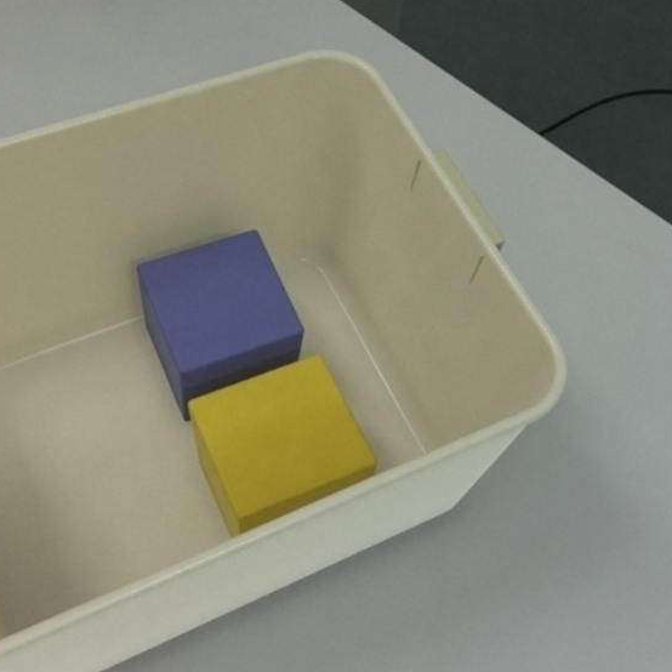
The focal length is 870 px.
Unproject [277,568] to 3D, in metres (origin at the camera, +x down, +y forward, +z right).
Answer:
(0.091, 0.338, -0.023)

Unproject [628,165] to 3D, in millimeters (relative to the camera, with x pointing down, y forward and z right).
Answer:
(-299, 1550, 515)

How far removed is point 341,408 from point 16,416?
16.7cm

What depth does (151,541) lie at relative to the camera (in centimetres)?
39.8

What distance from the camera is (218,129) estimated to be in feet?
1.251

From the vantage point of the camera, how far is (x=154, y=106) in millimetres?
355

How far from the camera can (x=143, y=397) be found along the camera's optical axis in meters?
0.434

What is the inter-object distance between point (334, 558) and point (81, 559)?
0.378ft

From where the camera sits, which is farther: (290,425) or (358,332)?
(358,332)

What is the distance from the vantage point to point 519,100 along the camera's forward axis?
5.268 feet

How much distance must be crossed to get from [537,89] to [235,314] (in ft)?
4.499

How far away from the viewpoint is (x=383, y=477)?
0.924 ft

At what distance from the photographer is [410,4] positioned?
1.707 metres

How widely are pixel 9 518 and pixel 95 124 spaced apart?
183 millimetres

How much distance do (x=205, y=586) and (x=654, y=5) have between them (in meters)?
1.775

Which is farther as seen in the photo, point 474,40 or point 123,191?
point 474,40

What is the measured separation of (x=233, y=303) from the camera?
39.6cm

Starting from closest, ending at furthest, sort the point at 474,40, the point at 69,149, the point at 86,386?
the point at 69,149, the point at 86,386, the point at 474,40

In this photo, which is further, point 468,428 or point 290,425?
point 468,428

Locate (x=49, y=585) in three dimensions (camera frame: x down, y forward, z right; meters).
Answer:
(0.111, 0.385, -0.128)

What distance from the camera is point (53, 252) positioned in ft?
1.292

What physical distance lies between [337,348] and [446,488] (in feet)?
0.413

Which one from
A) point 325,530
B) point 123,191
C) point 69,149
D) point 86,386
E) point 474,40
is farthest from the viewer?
point 474,40
